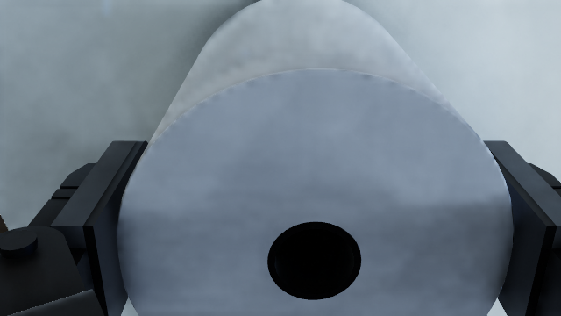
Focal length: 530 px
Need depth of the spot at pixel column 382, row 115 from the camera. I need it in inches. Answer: 3.3 in.
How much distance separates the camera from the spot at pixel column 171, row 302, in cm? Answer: 9.8 cm.
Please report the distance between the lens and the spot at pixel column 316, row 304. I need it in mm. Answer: 98 mm.
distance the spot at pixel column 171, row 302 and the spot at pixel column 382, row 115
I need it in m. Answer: 0.051 m.
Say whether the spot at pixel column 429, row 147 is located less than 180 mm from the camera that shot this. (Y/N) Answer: Y.
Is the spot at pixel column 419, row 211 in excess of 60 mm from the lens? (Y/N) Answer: Y.
